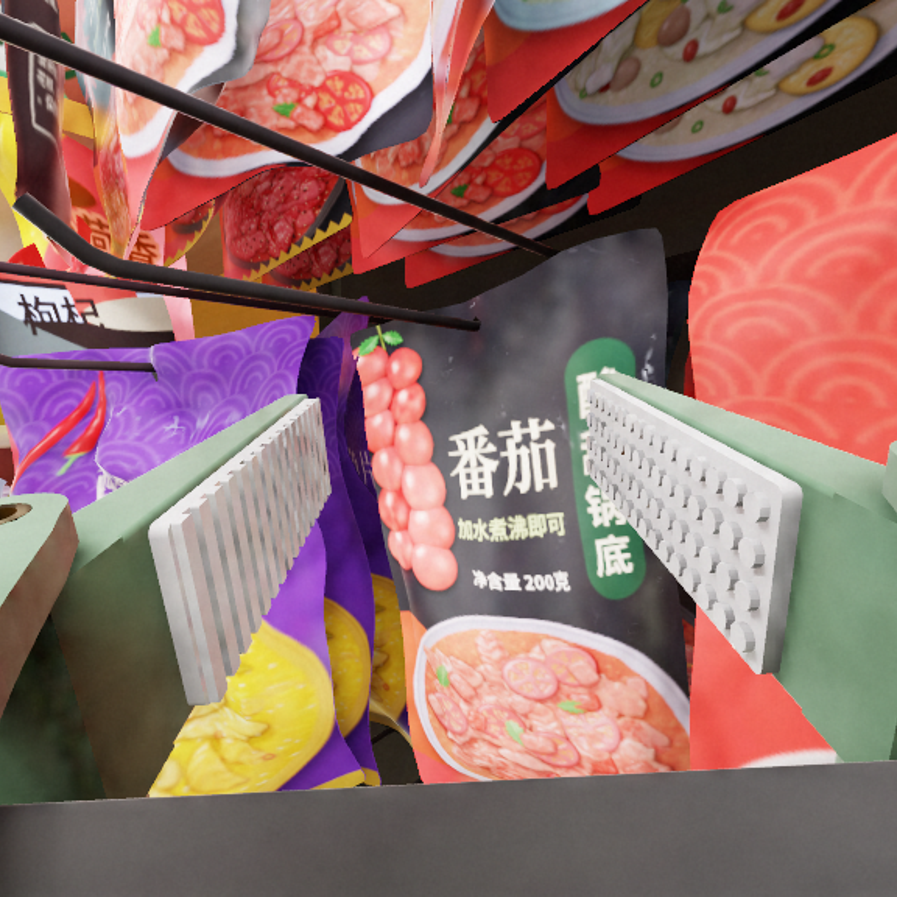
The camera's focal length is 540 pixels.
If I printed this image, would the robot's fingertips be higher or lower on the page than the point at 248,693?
higher
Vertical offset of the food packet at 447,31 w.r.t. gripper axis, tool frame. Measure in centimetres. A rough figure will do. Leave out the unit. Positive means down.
-10
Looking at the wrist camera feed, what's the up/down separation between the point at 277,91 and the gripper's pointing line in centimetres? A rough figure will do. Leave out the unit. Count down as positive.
-10
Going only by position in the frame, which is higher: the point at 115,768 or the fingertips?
the fingertips
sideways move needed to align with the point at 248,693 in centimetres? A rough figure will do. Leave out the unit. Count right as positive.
-9
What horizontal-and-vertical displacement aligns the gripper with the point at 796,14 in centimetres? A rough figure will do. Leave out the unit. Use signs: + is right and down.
10, -11
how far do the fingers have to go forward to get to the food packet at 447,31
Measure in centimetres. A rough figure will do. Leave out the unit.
6
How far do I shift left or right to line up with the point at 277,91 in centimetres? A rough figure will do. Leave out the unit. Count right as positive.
-6
